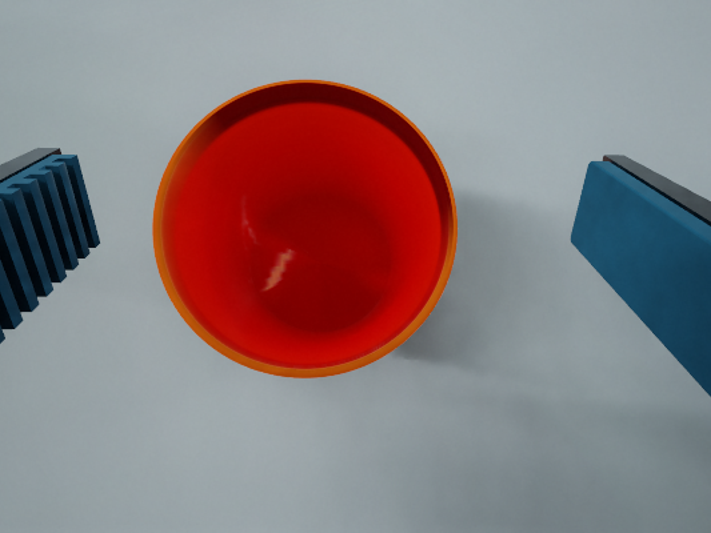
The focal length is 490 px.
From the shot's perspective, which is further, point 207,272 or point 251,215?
point 251,215

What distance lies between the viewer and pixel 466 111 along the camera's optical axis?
0.197 meters

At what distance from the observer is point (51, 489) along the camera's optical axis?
0.581 feet

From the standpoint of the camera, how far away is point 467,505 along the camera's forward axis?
0.180m

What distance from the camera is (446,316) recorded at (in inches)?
7.38

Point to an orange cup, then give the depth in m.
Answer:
[311,172], 0.164 m

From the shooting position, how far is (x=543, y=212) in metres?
0.193

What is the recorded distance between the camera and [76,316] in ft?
0.604

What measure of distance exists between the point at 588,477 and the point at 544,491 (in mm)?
17

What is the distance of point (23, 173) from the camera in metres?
0.073

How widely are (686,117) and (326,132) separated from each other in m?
0.158

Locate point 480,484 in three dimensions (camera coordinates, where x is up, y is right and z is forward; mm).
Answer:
(-80, 46, 181)

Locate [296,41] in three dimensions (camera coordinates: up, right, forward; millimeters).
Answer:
(90, -23, 198)

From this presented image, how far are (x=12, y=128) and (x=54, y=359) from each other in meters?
0.089

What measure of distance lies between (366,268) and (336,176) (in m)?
0.038

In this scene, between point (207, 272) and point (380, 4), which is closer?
point (207, 272)

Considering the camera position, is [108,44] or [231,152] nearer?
[231,152]

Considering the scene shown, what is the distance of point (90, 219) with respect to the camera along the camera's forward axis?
86mm
